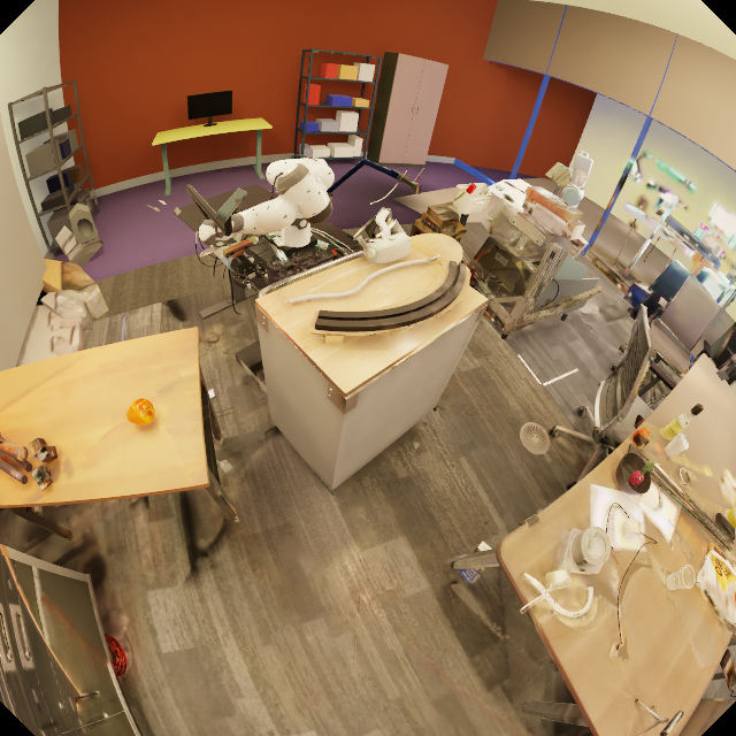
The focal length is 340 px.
How far away does the grey white rope seen at (352, 292) sit from the point where this was shot, in cm? Format: JSON Answer: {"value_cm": 109.5}
How far is the black curved track seen at (398, 321) from where the picture was taken, in cm? Format: JSON Answer: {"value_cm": 95.2}
From the camera's point of view, is the surface at (361, 334) more than 50 centimeters away? Format: JSON Answer: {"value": true}
